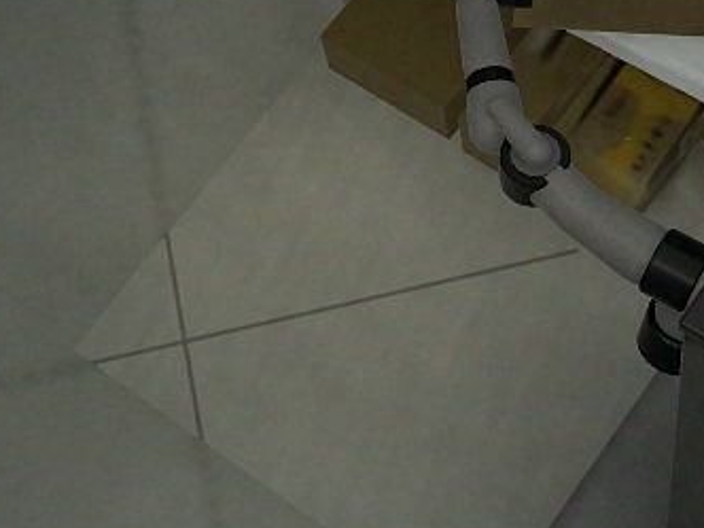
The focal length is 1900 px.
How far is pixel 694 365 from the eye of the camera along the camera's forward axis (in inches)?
73.67

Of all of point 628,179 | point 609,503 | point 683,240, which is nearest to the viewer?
point 683,240

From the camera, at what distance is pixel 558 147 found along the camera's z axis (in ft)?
7.68

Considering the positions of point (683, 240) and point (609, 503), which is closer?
point (683, 240)

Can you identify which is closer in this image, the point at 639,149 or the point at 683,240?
the point at 683,240

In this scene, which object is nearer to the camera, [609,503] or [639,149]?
[609,503]

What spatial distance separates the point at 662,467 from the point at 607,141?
1.921ft

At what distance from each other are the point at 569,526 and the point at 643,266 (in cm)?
62.9

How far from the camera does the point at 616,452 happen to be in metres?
2.82

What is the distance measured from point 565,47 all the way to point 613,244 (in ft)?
3.12

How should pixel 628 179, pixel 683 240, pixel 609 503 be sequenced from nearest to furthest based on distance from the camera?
pixel 683 240
pixel 609 503
pixel 628 179

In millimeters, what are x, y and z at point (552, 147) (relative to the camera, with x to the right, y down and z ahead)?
(247, -144, 2340)

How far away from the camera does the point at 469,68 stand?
2409mm

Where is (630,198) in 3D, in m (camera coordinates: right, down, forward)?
(0.449, -0.106, 3.062)

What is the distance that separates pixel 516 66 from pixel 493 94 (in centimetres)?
81.9

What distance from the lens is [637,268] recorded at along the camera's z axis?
2.28m

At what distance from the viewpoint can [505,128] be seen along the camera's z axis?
2.34m

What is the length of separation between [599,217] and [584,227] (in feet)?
0.07

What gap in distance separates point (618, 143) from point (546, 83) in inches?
6.45

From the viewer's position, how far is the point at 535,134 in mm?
2325

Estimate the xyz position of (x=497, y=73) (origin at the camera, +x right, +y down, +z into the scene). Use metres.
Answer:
(0.183, -0.240, 2.390)

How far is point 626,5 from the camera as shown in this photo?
8.992 ft

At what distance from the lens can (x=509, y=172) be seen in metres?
2.33
